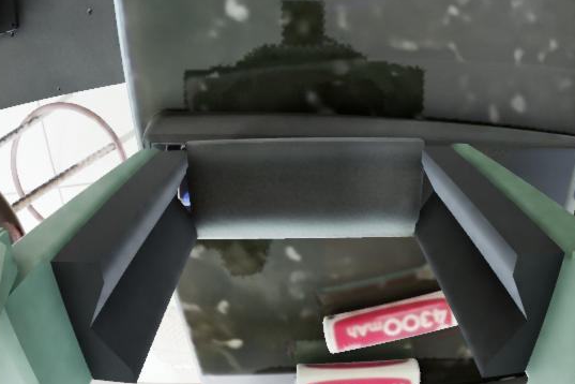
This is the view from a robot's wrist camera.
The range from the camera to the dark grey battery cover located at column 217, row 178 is 3.7 inches.
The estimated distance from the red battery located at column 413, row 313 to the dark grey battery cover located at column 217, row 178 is 3.6 inches.
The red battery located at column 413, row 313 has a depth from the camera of 5.8 inches.
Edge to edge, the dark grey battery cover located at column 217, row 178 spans 0.9 inches.
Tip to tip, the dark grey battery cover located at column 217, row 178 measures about 2.1 inches.
